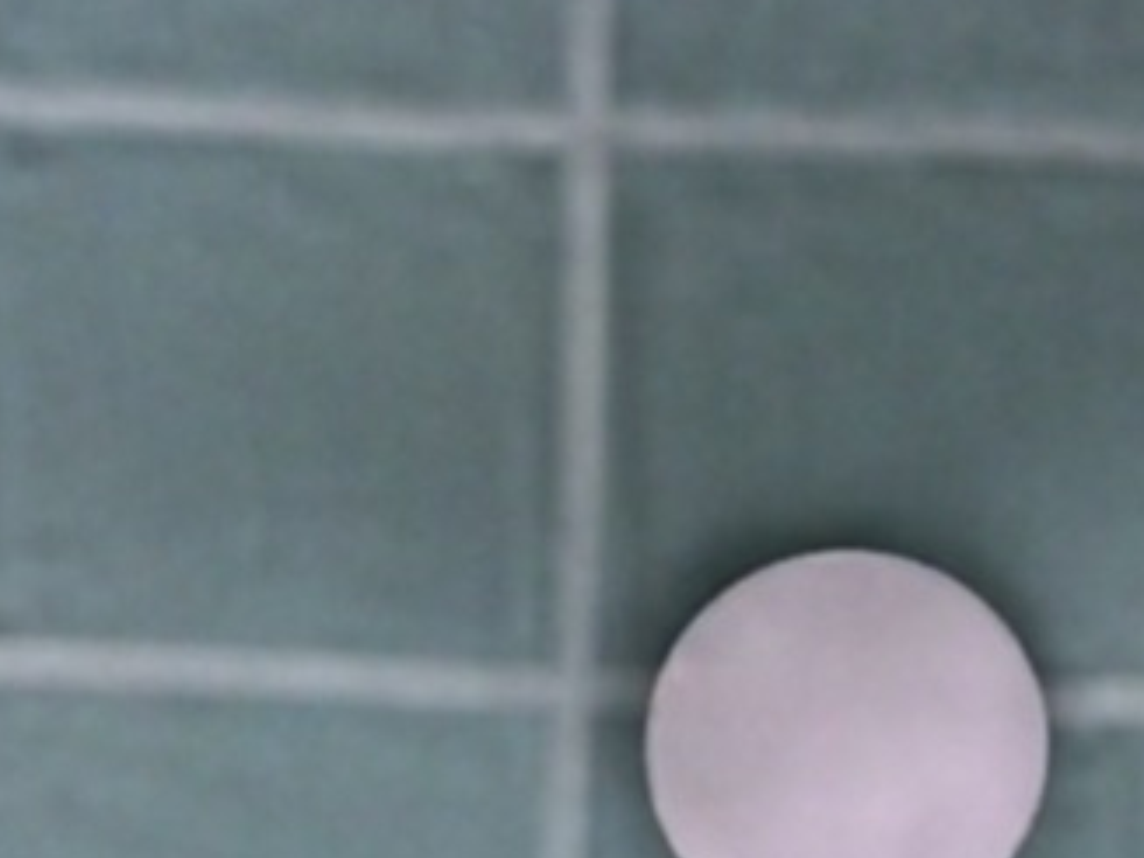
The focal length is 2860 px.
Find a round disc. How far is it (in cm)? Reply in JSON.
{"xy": [893, 691], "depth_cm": 20.2}
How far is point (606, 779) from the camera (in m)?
0.208
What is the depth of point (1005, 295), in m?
0.205
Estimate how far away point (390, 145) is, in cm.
20.2
